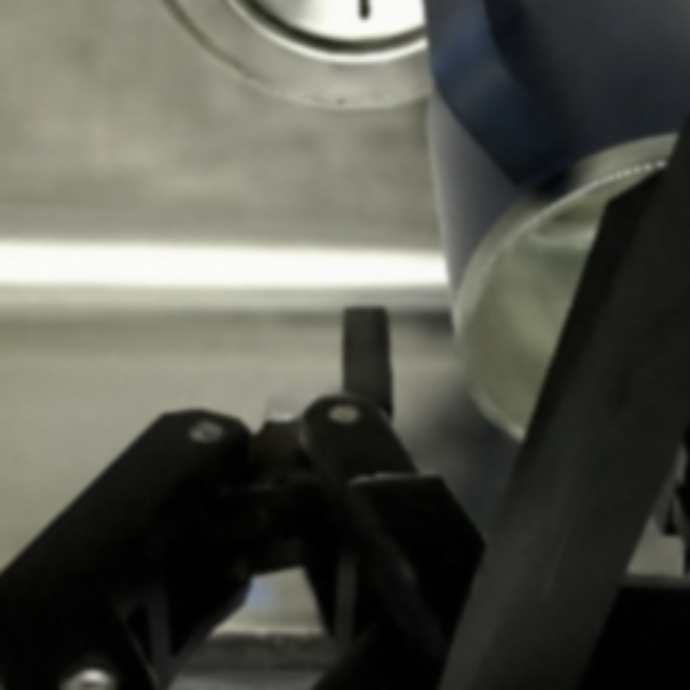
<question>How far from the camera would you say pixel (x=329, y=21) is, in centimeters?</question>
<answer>27.3 cm from the camera.</answer>
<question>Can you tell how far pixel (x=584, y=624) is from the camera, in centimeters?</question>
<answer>It's about 7.7 cm away.</answer>
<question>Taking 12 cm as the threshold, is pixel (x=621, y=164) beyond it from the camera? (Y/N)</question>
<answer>Y</answer>
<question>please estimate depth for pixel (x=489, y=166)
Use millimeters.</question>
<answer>It's roughly 210 mm from the lens.</answer>
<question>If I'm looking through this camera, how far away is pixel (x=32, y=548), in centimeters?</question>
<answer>9.9 cm from the camera.</answer>
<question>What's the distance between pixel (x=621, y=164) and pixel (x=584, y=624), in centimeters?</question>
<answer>I get 12.2 cm.</answer>
